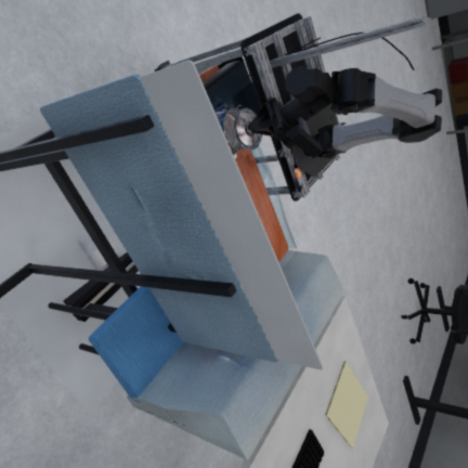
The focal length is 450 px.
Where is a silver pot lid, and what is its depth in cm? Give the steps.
Position in the image: (252, 142)
Edges: (241, 108), (252, 149)
Span in the image = √((252 - 241)² + (149 - 108)²) = 42 px
Physical span ≈ 9.7 cm
Depth = focal length · physical span / span in the image = 450 · 9.7 / 42 = 103.9 cm
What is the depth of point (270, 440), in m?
1.277
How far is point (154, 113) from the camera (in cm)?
73.5
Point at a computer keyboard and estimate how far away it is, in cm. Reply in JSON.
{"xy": [309, 445], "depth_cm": 141.6}
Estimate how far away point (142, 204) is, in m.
0.913
